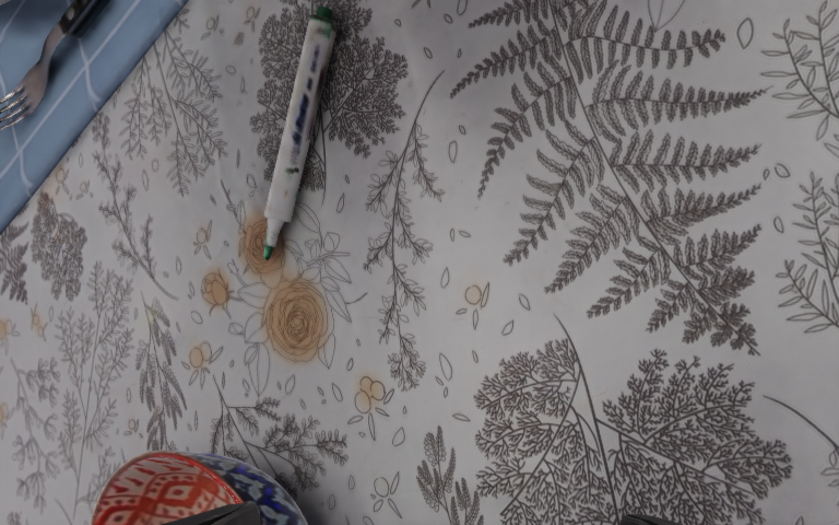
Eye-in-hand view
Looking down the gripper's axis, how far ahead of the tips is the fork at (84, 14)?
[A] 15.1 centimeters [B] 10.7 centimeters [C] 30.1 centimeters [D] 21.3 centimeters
[C]
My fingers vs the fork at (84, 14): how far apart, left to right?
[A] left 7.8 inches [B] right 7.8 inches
[A]
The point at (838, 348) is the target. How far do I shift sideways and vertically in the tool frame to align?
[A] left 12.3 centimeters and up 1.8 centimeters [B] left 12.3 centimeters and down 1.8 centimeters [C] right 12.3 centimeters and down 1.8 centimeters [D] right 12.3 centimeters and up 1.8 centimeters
[C]
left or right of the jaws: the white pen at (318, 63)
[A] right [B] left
[B]
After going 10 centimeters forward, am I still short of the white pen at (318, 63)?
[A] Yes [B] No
[A]
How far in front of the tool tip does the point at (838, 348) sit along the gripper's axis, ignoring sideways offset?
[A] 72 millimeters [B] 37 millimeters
[A]
